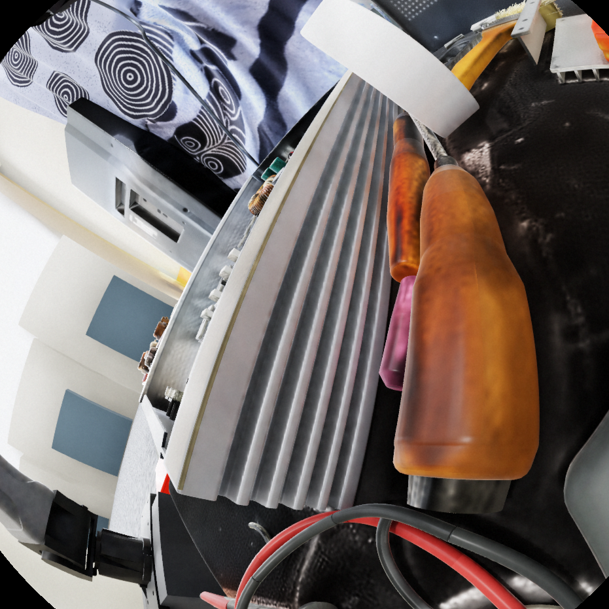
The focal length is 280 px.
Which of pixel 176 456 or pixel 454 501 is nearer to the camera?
pixel 454 501

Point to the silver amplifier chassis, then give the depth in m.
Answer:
(286, 298), 0.075 m

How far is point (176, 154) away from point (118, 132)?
0.543 ft

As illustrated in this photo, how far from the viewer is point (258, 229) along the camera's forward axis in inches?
3.31

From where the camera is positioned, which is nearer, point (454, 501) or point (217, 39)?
point (454, 501)

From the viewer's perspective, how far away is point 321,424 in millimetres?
68

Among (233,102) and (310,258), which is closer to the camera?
(310,258)

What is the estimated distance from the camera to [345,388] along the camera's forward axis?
0.250ft

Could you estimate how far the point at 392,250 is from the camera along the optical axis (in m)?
0.084

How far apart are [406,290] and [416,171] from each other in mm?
54

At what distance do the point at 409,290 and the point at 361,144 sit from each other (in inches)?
3.43

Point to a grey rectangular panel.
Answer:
(177, 183)

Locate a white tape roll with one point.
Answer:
(417, 75)

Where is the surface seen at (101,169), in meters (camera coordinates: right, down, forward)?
(-0.543, -0.359, 0.531)

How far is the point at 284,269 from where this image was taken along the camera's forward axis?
0.073 m

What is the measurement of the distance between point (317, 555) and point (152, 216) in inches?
33.29

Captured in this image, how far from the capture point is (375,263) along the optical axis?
0.344 ft

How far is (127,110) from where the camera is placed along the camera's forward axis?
1.378 feet

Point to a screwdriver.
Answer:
(487, 384)

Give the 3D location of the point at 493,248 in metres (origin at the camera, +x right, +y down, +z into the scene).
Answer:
(0.041, -0.012, 0.049)

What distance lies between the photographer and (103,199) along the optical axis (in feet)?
2.154
